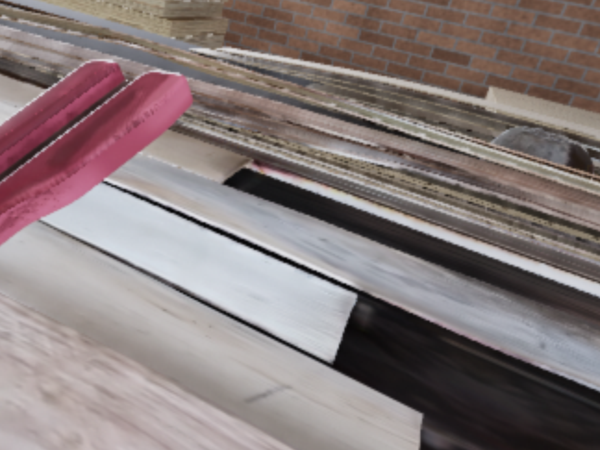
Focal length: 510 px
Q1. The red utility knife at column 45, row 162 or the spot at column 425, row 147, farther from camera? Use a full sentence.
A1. Depth comparison of the red utility knife at column 45, row 162 and the spot at column 425, row 147: the farther is the spot at column 425, row 147.

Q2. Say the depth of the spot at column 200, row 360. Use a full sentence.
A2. From the viewpoint of this photo, the spot at column 200, row 360 is 24.4 centimetres away.

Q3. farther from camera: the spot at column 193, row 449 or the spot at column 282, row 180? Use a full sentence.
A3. Of the spot at column 193, row 449 and the spot at column 282, row 180, the camera is farther from the spot at column 282, row 180.

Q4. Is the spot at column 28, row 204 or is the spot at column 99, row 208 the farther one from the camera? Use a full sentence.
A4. Given the spot at column 28, row 204 and the spot at column 99, row 208, the farther one from the lens is the spot at column 99, row 208.

